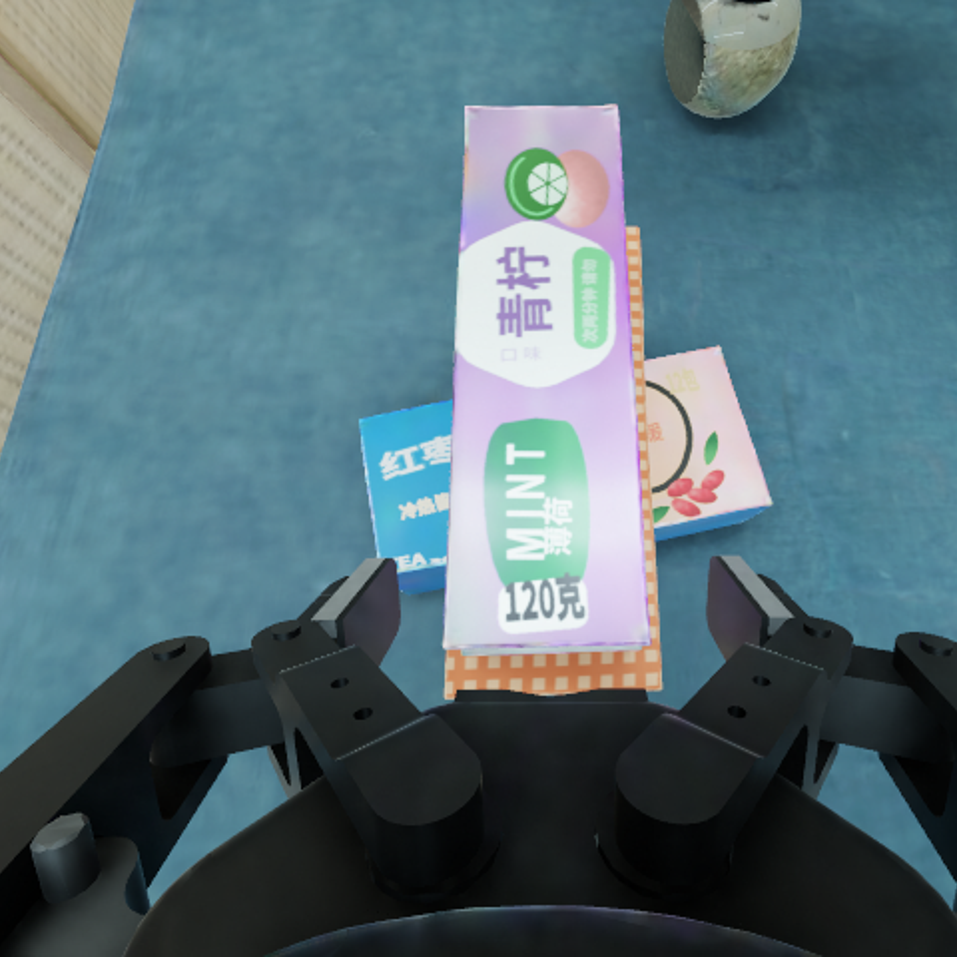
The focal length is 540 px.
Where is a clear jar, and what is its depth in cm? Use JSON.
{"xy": [708, 74], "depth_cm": 37.4}
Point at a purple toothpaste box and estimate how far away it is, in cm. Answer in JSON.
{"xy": [563, 214], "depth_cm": 17.7}
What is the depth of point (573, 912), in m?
0.027
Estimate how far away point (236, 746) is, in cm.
9.8
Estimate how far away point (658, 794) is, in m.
0.056
